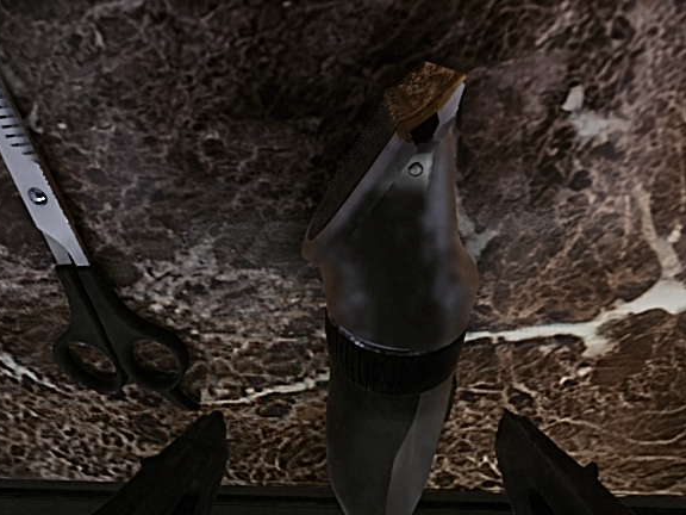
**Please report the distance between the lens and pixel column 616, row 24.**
around 87 mm

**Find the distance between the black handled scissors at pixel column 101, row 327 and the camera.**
around 139 mm

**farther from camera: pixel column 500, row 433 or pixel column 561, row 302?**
pixel column 561, row 302

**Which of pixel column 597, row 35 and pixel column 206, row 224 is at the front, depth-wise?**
pixel column 597, row 35

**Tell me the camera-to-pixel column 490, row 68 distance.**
around 94 mm

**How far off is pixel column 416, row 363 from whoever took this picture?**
around 89 mm

